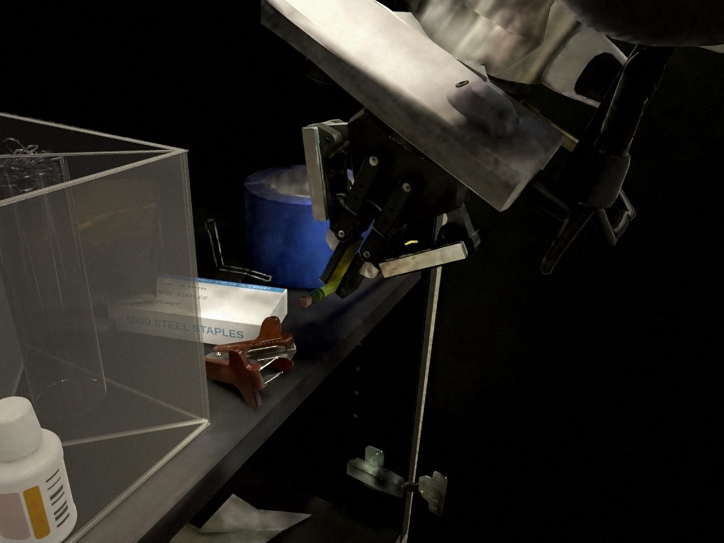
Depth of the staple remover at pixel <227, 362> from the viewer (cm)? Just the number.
34.4

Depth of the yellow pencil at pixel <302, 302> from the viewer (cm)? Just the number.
36.7

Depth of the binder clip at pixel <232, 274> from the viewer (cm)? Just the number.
46.2

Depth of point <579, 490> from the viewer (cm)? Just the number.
53.2

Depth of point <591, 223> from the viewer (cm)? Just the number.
44.7

